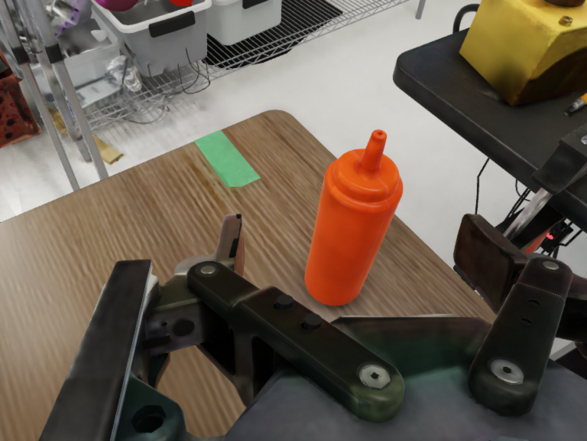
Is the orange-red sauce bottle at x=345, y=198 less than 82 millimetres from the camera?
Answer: No.
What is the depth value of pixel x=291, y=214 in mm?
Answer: 274 millimetres.
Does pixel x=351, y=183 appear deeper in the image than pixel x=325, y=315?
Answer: No.
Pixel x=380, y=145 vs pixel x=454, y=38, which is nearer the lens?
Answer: Pixel x=380, y=145.
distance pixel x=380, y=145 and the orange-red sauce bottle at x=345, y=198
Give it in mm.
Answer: 26 millimetres.
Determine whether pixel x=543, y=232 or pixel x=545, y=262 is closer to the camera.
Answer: Pixel x=545, y=262.
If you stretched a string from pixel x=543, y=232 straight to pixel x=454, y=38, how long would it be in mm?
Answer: 179 millimetres.
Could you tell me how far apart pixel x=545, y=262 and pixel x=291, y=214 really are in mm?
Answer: 172 millimetres.
